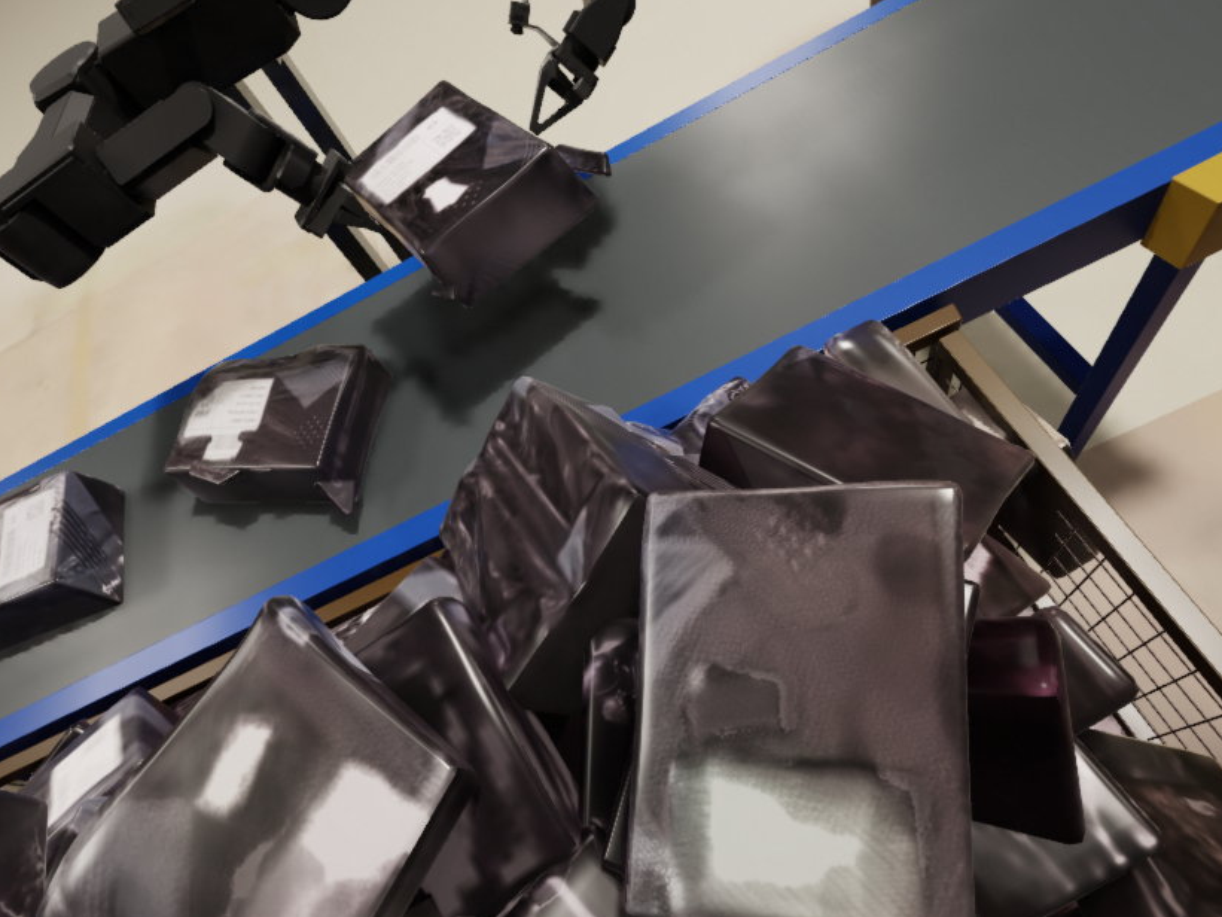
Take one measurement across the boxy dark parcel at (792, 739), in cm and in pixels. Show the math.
Actual size ≈ 21.2 cm
Edge pixels: (634, 739), (968, 739)
Apparent size = 968 − 634 = 334 px
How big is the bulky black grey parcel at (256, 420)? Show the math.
Actual size ≈ 31.9 cm
Edge pixels: (183, 413), (375, 432)
Apparent size = √((375 − 183)² + (432 − 413)²) = 193 px
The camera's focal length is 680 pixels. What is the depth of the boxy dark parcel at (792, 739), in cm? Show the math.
Distance = focal length × actual size ÷ apparent size = 680 × 21.2 ÷ 334 = 43.2 cm
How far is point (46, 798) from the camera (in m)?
0.885
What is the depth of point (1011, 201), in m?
0.930
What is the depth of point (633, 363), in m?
1.015
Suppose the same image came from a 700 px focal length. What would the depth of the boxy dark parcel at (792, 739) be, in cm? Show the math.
Distance = focal length × actual size ÷ apparent size = 700 × 21.2 ÷ 334 = 44.4 cm
